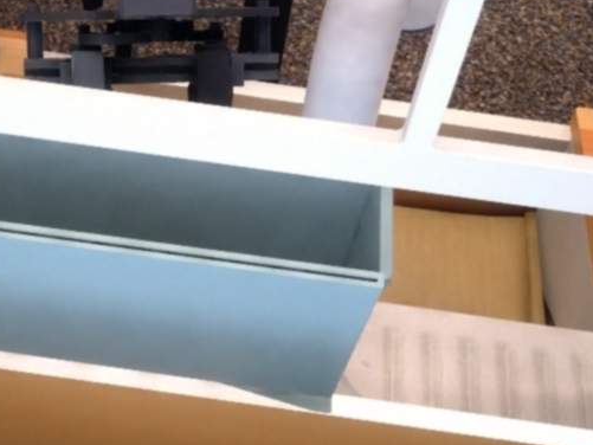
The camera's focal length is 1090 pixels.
1. Compared with the spot at pixel (x=578, y=130), is the spot at pixel (x=211, y=84) closer to the camera? Answer in JSON.
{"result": true}
2. Tell me the distance from the viewpoint to the spot at pixel (x=437, y=200). In inches, please. Answer in JSON.
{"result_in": 28}
3. Check: the spot at pixel (x=404, y=271) nearer than 60in to camera? Answer in JSON.
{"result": true}
4. Now find how far the spot at pixel (x=404, y=271) is from the spot at pixel (x=373, y=294). In inches, please. Answer in JSON.
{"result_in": 13}
5. distance the spot at pixel (x=290, y=146) and the spot at pixel (x=83, y=389)
In inches, please. Answer in JSON.
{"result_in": 6}
6. Report the depth value at the spot at pixel (x=373, y=294). In inches, please. Answer in JSON.
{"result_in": 14}
7. What's the range from the camera to the spot at pixel (x=290, y=146) (inches)? Answer in JSON.
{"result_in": 12}
8. Tell me the distance between the camera and the spot at pixel (x=83, y=389). In inches, please. Answer in JSON.
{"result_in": 16}
